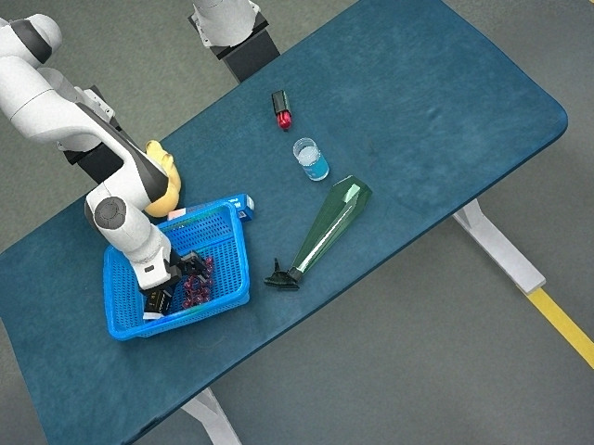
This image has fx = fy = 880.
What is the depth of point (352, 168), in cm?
207.8
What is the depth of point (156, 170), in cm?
179.6
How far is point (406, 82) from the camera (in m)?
2.15
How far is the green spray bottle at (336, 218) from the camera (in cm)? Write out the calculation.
Real size ~ 24.6 cm
Opposite edges: (304, 274), (359, 179)
Size in the image = sqrt((359 - 304)**2 + (274 - 179)**2) = 110 px
Depth = focal length * real size / size in the image = 880 * 24.6 / 110 = 196.8 cm
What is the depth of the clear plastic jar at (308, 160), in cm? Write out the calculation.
Real size ~ 5.3 cm
Opposite edges: (301, 165), (321, 153)
Size in the image = sqrt((321 - 301)**2 + (165 - 153)**2) = 23 px
Depth = focal length * real size / size in the image = 880 * 5.3 / 23 = 202.8 cm
